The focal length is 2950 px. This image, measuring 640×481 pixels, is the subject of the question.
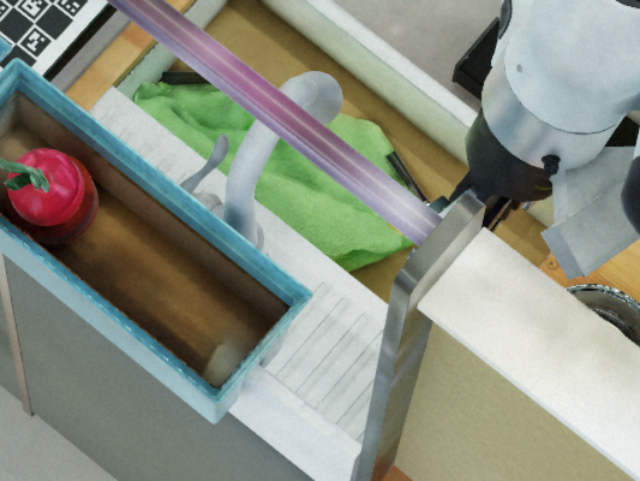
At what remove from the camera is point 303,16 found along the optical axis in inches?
87.39

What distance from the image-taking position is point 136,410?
2331mm

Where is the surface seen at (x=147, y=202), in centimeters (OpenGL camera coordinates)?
(-11.6, 2.5, -197.9)

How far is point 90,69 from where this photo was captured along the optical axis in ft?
7.060

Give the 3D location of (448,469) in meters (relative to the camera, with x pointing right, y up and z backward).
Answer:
(0.086, -0.152, -1.965)

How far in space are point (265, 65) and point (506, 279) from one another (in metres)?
0.659

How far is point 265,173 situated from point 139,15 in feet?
1.801

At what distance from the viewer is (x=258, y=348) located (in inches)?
75.85

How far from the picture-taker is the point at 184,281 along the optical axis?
1992mm

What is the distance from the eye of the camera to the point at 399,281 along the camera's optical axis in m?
1.578

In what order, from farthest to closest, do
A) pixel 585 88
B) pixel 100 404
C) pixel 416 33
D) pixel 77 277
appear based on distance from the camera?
pixel 416 33
pixel 100 404
pixel 77 277
pixel 585 88

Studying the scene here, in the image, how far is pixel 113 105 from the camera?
2.144m

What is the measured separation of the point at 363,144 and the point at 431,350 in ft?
1.541

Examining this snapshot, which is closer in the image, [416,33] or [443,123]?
[443,123]

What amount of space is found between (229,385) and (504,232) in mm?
374

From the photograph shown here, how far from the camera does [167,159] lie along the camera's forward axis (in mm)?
2134

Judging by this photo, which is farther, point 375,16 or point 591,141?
point 375,16
